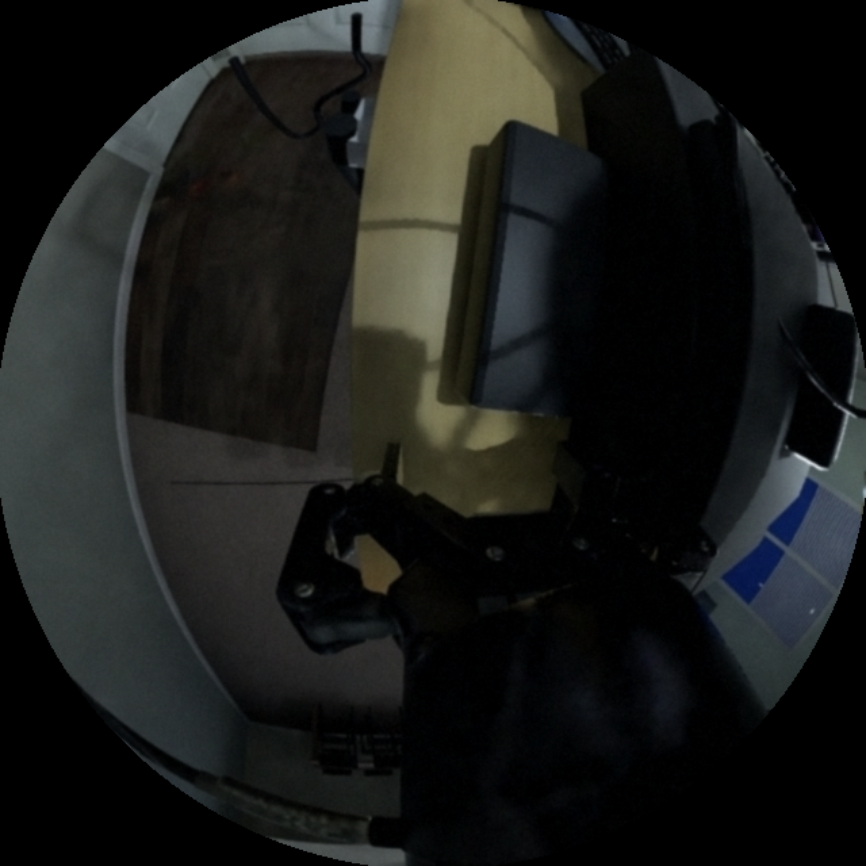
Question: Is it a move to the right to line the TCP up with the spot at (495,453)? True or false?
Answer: true

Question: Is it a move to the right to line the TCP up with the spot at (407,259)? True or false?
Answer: false

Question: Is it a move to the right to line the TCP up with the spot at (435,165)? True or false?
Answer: false

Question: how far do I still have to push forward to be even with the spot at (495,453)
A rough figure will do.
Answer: 1 centimeter

